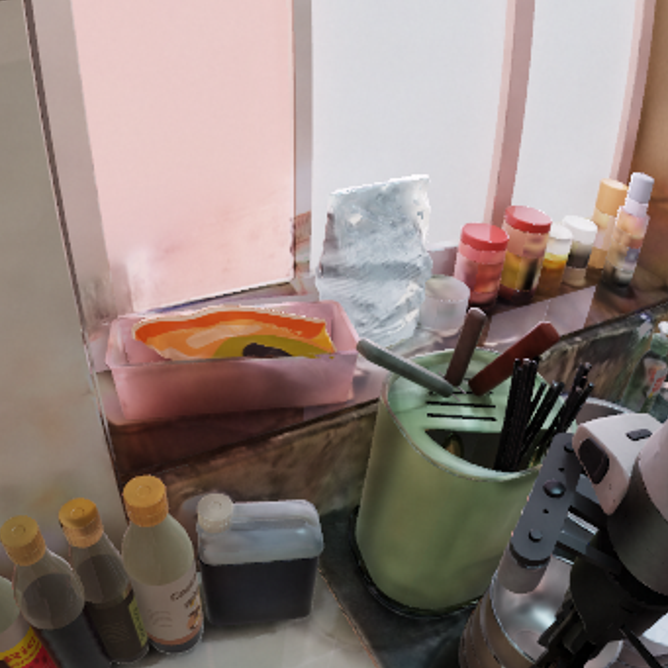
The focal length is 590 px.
What's the z-distance of the red-lidded spice jar at 480,283 from the camera? Measure in centimeters. Format: JSON
=> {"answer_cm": 79.3}
What's the z-distance of the bottle at 12,653 from the camera? Measure in centimeters. Format: JSON
=> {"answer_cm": 40.5}
What's the z-distance of the spot at pixel 655,0 from the camera? Measure in centimeters. Format: JSON
=> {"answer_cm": 80.7}
What's the z-distance of the plastic jug at 261,584 from the camera? Measure in centimeters. Format: JSON
=> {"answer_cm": 53.5}
What's the z-distance of the spot at pixel 200,471 from the camera? Measure in centimeters. Format: JSON
=> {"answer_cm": 54.5}
What's the z-distance of the spot at pixel 51,102 from the camera? Measure in centimeters. Format: JSON
=> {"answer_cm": 46.8}
Compute the depth of the spot at pixel 524,625 in camera coordinates. Measure in centimeters. Format: JSON
=> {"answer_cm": 53.3}
